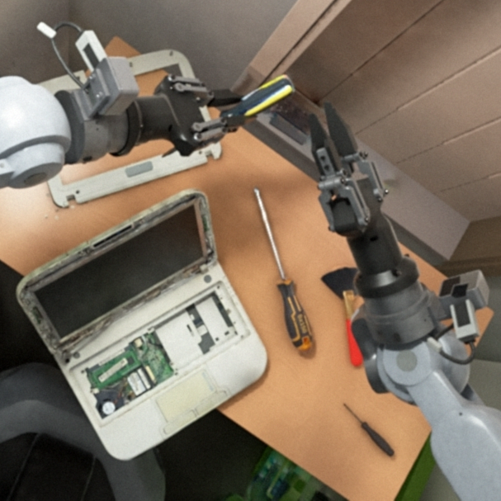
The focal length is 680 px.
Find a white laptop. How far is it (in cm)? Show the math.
Location: (124, 366)
Edges: (65, 375), (229, 283)
Size in the image = sqrt((229 - 65)^2 + (375 - 283)^2) = 188 px
True size ≈ 26.4 cm
Depth = focal length * true size / size in the image = 680 * 26.4 / 188 = 95.5 cm
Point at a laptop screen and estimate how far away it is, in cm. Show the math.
Location: (110, 283)
Edges: (42, 316), (202, 224)
Size in the image = sqrt((202 - 42)^2 + (316 - 224)^2) = 185 px
True size ≈ 23.4 cm
Depth = focal length * true size / size in the image = 680 * 23.4 / 185 = 86.0 cm
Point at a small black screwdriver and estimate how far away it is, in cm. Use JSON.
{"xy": [373, 436], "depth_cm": 101.9}
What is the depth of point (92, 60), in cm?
64.5
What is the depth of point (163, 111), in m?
0.722
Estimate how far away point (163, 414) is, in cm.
95.1
